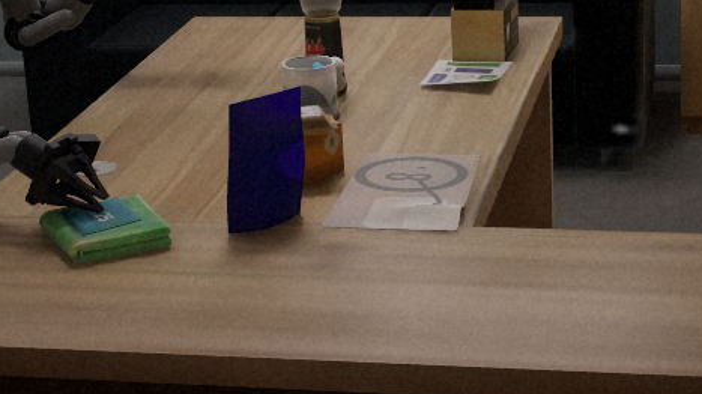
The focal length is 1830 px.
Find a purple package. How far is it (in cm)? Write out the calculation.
Pixel: (278, 155)
Endpoints: (266, 94), (266, 228)
Apparent size = 228 - 94 = 134 px
True size: about 19.6 cm
Distance = focal length * true size / apparent size = 1830 * 19.6 / 134 = 267.7 cm
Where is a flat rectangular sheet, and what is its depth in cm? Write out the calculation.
Pixel: (408, 178)
Endpoints: (342, 190), (468, 193)
Apparent size = sqrt((468 - 342)^2 + (193 - 190)^2) = 126 px
True size: about 18.8 cm
Distance = focal length * true size / apparent size = 1830 * 18.8 / 126 = 273.0 cm
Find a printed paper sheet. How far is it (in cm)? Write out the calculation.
Pixel: (474, 75)
Endpoints: (428, 73), (507, 68)
Apparent size = sqrt((507 - 428)^2 + (73 - 68)^2) = 79 px
True size: about 14.3 cm
Distance = focal length * true size / apparent size = 1830 * 14.3 / 79 = 331.3 cm
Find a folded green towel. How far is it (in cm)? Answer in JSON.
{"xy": [121, 238], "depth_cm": 249.1}
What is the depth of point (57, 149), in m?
2.58
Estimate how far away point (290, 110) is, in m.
2.54
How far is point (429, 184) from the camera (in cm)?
270.7
